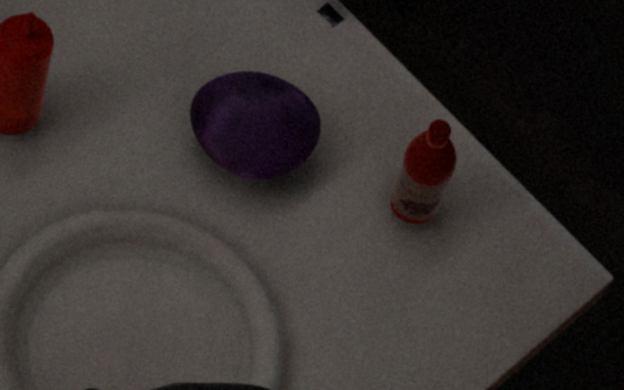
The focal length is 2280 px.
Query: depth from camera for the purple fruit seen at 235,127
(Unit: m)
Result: 1.38 m
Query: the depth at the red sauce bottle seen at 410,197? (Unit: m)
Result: 1.40 m
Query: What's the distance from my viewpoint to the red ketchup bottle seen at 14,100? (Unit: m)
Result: 1.37 m
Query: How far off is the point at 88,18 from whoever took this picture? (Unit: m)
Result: 1.46 m
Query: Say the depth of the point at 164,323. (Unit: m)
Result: 1.37 m
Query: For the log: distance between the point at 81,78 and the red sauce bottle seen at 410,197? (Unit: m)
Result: 0.22 m
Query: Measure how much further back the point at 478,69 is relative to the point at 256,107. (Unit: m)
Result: 1.05 m
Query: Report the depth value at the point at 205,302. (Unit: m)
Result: 1.38 m
